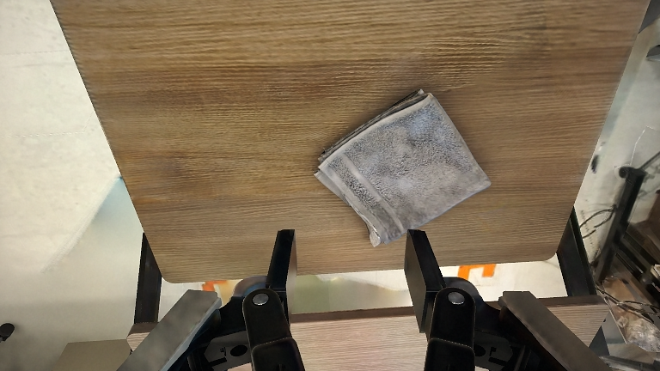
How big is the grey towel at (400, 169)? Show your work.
Actual size ≈ 17.0 cm
Endpoints: (347, 203), (459, 134)
Apparent size = √((459 - 347)² + (203 - 134)²) = 132 px
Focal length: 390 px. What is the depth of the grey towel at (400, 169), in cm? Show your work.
Depth = focal length · actual size / apparent size = 390 · 17.0 / 132 = 50.2 cm
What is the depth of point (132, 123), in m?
0.477
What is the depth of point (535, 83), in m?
0.469
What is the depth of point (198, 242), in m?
0.587
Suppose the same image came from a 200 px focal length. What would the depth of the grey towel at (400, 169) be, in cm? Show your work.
Depth = focal length · actual size / apparent size = 200 · 17.0 / 132 = 25.8 cm
